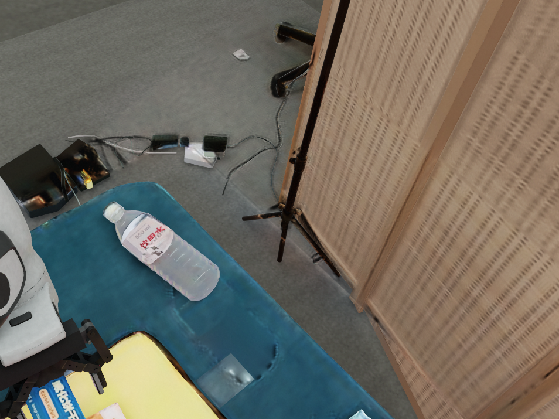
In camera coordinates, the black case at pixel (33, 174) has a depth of 195.7 cm.
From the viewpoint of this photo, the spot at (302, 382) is 89.2 cm away.
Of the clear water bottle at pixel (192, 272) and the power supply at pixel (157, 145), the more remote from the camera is the power supply.
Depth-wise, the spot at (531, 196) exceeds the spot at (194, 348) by 14.2 cm.
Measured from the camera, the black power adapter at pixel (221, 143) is 214.3 cm away.
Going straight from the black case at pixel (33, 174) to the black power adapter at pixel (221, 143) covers 65.7 cm.
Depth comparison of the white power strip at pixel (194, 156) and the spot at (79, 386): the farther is the white power strip at pixel (194, 156).
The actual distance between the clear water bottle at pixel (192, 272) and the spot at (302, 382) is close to 24.3 cm.
